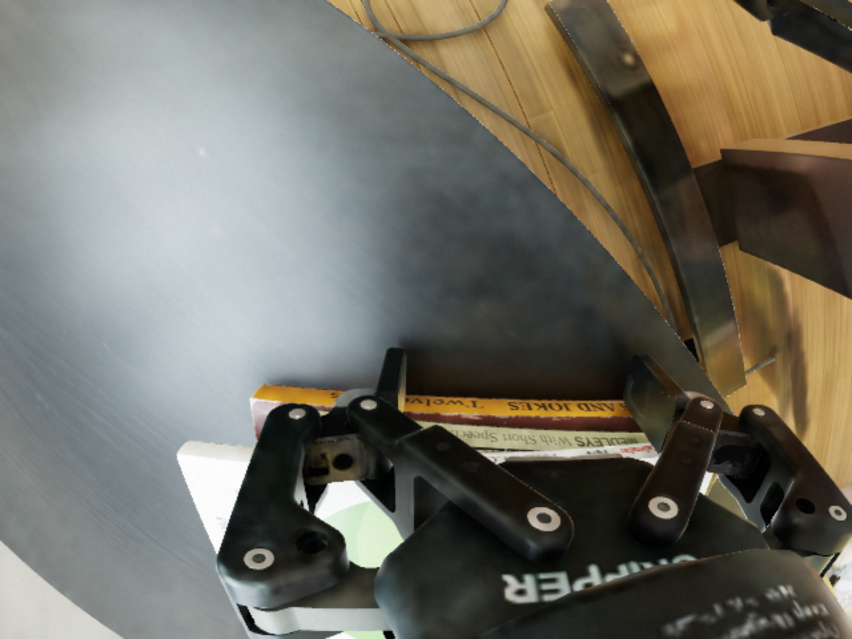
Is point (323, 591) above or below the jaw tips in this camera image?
Below
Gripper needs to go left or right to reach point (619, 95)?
Right
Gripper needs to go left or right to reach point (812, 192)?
Right
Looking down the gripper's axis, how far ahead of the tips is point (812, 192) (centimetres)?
19.7 cm
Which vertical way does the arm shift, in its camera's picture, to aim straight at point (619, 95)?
Up
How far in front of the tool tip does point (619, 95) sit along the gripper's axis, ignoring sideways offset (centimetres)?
36.8 cm
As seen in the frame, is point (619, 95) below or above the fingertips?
Above
